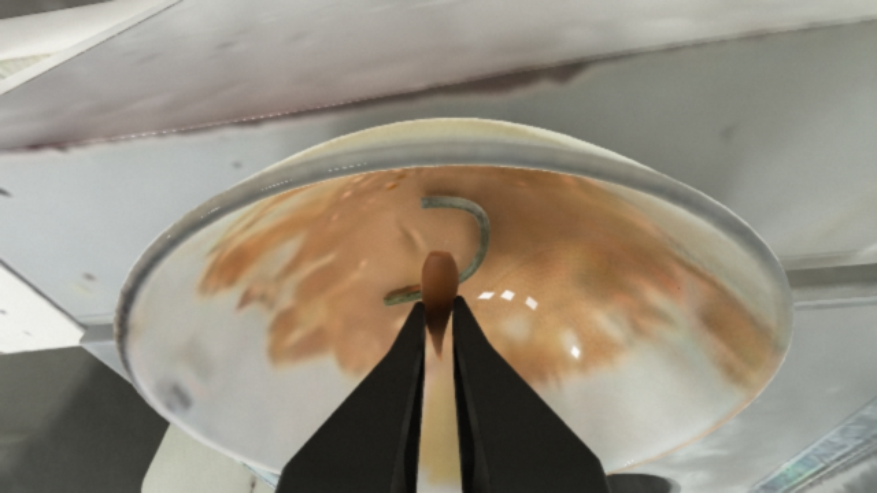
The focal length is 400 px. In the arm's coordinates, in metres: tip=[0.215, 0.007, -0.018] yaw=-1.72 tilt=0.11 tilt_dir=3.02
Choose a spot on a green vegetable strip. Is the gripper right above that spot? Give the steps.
Green vegetable strip: pixel (443, 201)
Where the gripper would land: (438, 241)
Offset right in the image ≈ 0.001 m
Offset up in the image ≈ 0.025 m
Image right, in the arm's axes = (cos(yaw), sin(yaw)) = (cos(-1.72), sin(-1.72)) = (-0.149, -0.989)
Image up, in the arm's axes = (-sin(yaw), cos(yaw)) = (0.989, -0.149)
Move = offset right * image right + offset up * image up = 0.001 * (-0.149, -0.989) + 0.025 * (0.989, -0.149) = (0.025, -0.005) m
Goal = tip + move = (0.215, 0.007) + (0.025, -0.005) = (0.240, 0.002) m
Length of the move = sqrt(0.025^2 + (-0.005)^2) = 0.025 m
Lined up (within 0.02 m)? 0.025 >= 0.02, so no
